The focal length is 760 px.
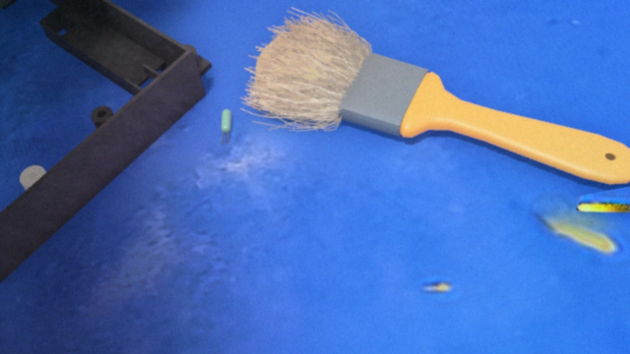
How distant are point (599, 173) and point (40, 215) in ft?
0.705

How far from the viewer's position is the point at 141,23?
0.329 meters

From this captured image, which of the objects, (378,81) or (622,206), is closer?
(622,206)

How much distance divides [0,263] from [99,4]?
12.6 centimetres

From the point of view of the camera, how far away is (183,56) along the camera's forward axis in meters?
0.315

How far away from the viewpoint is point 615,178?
0.287m

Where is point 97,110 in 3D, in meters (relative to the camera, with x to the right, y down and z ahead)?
(-0.090, -0.028, 0.315)

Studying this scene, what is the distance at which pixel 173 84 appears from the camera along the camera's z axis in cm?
31.8

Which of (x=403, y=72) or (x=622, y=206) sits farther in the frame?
(x=403, y=72)

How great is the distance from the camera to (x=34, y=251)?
0.302m

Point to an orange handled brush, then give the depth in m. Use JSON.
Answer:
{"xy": [311, 72], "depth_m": 0.319}

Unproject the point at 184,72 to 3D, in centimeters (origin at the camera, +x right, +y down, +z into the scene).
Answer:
(-5.5, -4.4, 32.0)

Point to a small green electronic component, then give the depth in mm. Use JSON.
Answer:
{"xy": [226, 115], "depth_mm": 329}

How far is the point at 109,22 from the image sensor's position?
0.351m

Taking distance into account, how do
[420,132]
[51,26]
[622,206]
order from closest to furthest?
[622,206] → [420,132] → [51,26]

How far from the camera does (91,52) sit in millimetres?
346

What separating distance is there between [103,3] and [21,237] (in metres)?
0.114

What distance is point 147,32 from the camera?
0.331m

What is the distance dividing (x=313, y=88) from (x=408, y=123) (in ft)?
0.139
